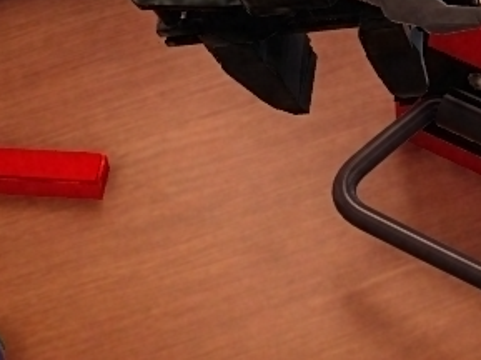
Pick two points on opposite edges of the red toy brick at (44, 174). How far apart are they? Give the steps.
True size ≈ 1.8 cm
Endpoints: (43, 196), (46, 150)
Apparent size = √((46 − 43)² + (196 − 150)²) = 46 px
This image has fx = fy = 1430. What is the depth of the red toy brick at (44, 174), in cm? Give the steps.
Distance = focal length × true size ÷ apparent size = 1430 × 1.8 ÷ 46 = 56.0 cm
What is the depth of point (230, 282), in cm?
53.2
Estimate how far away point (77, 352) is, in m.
0.52
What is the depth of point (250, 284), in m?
0.53
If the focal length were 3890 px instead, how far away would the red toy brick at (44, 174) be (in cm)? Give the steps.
Distance = focal length × true size ÷ apparent size = 3890 × 1.8 ÷ 46 = 152.2 cm
